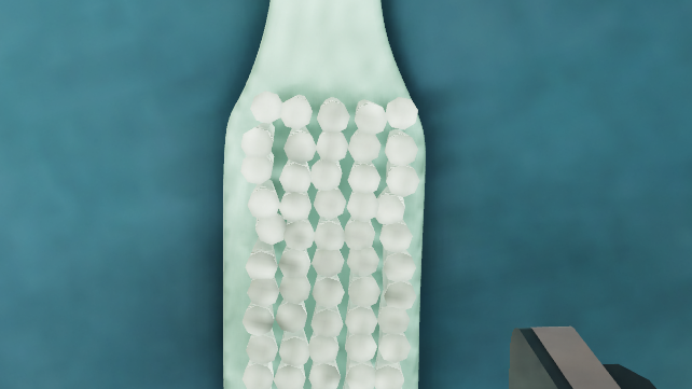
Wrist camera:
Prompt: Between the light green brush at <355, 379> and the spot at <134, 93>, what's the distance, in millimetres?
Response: 63

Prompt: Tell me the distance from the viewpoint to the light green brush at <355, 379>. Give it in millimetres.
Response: 203

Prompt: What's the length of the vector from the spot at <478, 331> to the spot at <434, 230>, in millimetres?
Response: 21

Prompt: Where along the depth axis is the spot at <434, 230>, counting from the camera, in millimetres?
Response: 218

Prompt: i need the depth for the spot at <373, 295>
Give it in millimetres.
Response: 200

